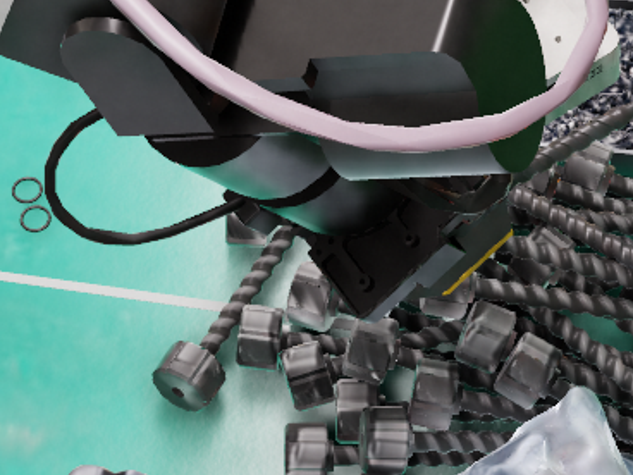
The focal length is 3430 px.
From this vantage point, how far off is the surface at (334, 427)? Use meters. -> 1.35 metres.
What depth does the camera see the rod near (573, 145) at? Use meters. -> It's roughly 1.29 metres from the lens.
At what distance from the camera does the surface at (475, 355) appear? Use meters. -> Roughly 1.31 metres from the viewpoint.
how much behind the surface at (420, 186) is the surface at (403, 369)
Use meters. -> by 0.24 metres
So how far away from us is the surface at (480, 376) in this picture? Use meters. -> I'd estimate 1.32 metres.
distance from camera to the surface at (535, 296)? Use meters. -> I'd estimate 1.32 metres.
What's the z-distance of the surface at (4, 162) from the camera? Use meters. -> Somewhere near 1.43 metres.
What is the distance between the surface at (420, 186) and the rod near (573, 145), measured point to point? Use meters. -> About 0.18 metres.
